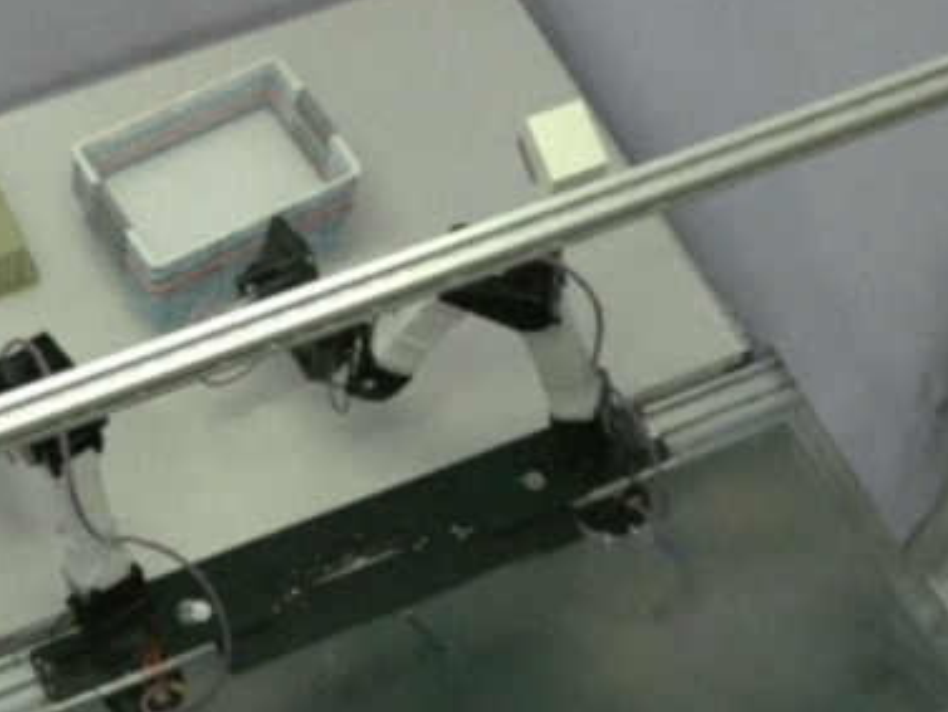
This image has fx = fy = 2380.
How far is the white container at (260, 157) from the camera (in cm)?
304.0
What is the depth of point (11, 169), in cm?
306.6
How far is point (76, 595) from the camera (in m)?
2.624
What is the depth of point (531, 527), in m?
2.823
